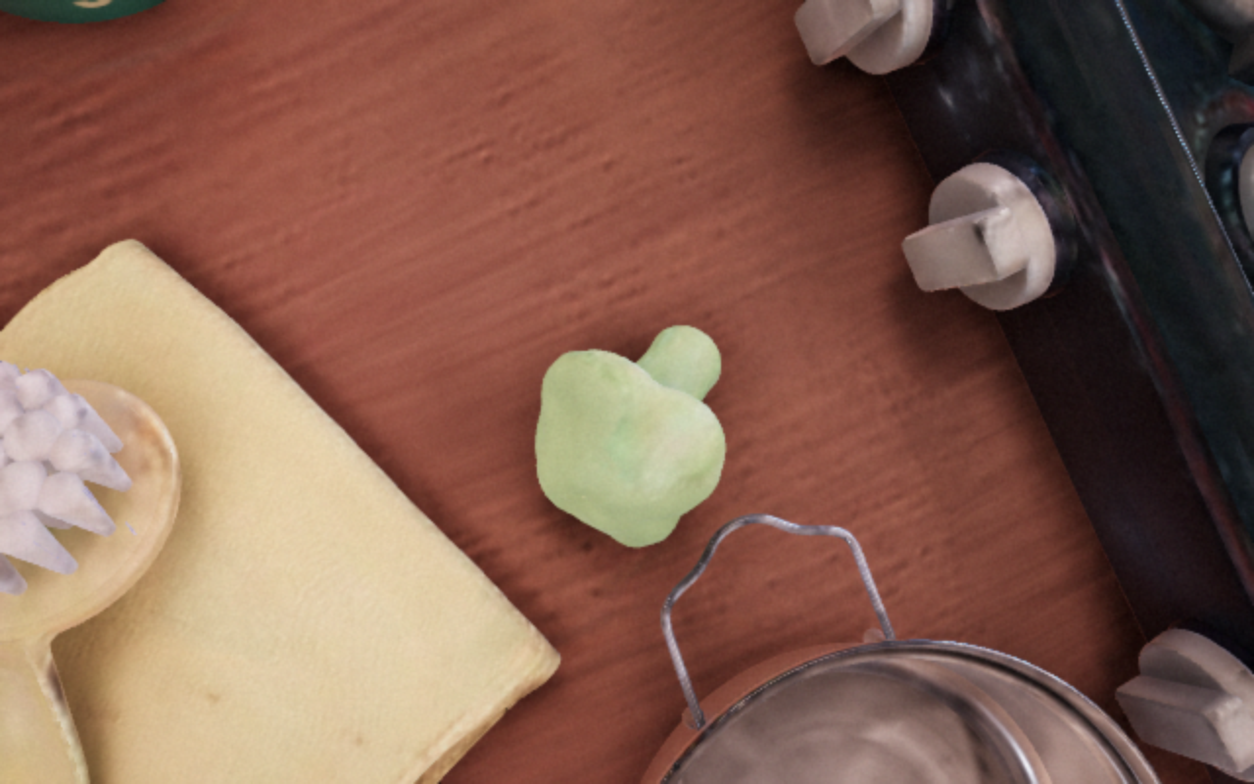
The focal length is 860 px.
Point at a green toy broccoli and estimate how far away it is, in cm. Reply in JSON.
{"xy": [590, 447], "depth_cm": 13.2}
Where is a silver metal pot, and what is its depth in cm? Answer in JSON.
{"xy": [865, 737], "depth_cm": 16.4}
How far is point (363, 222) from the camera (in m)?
0.161
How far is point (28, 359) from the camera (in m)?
0.142
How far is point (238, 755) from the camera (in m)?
0.142
